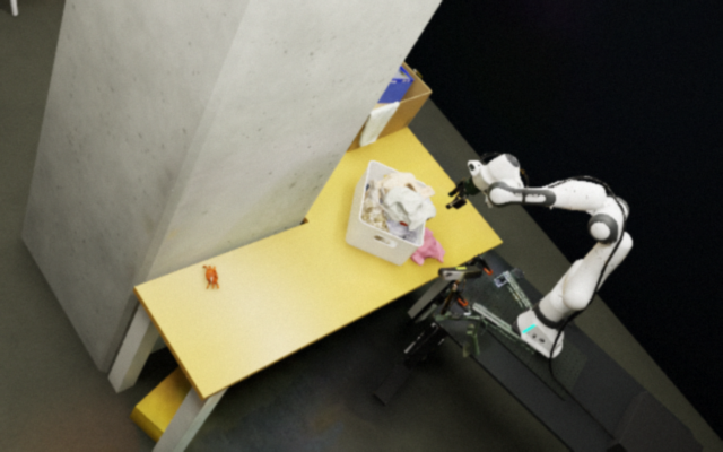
What depth does the camera see the point at column 583, row 337 at? Answer: 10.9 feet.
Estimate the camera's range to the point at column 76, row 396. Answer: 9.5 feet.
How far is it from the brown cardboard box at column 408, row 112 over to the white basket at column 360, row 233? Answer: 2.7 feet.
